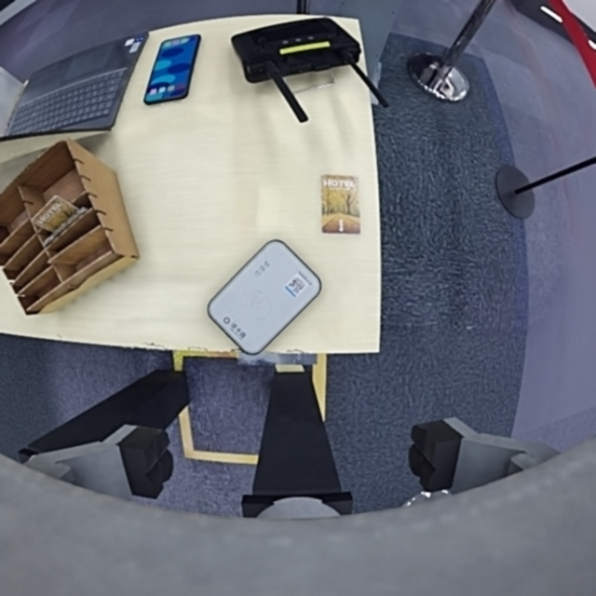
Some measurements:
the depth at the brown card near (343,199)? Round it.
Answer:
It's 38 cm away.
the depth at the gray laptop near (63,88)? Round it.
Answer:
It's 35 cm away.
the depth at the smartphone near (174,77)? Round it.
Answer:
It's 36 cm away.
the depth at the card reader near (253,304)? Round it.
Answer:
It's 36 cm away.
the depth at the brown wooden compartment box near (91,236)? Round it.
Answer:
It's 30 cm away.
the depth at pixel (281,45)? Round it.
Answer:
It's 32 cm away.
